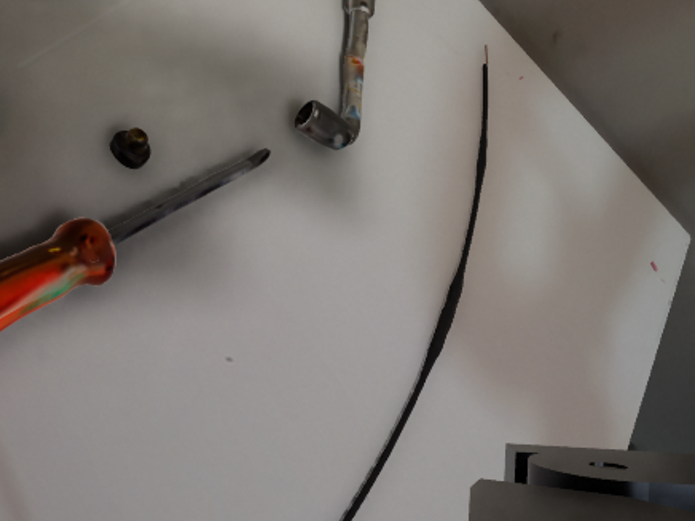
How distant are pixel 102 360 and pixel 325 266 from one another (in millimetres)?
118

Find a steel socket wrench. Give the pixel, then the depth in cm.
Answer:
[314, 117], 40.4 cm

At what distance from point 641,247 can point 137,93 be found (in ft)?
1.113

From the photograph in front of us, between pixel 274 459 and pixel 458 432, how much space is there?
0.099m

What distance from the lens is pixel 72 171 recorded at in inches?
13.06

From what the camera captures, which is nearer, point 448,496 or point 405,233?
point 448,496

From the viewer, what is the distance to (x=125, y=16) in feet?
1.258

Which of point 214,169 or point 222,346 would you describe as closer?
point 222,346

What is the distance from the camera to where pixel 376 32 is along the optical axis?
495 mm

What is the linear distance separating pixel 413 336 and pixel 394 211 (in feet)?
0.217

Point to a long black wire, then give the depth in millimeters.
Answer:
(455, 285), 432 millimeters

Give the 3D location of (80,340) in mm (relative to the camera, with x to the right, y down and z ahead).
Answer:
(-91, 27, 303)

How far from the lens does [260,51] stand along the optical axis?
428 mm

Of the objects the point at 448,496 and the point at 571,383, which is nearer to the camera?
the point at 448,496

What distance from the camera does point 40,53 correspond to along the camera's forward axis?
1.138ft

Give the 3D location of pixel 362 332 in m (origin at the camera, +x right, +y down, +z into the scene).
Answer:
(0.006, 0.031, 0.387)

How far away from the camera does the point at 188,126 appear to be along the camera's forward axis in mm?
378

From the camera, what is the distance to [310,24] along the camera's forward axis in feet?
1.514

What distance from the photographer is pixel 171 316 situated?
0.330 meters
